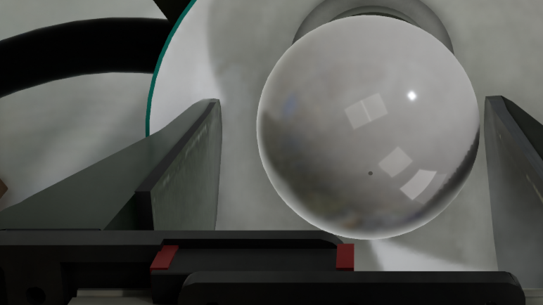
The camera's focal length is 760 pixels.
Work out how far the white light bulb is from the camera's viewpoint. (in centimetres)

16.9 cm

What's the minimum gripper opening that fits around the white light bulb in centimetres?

5.4 cm

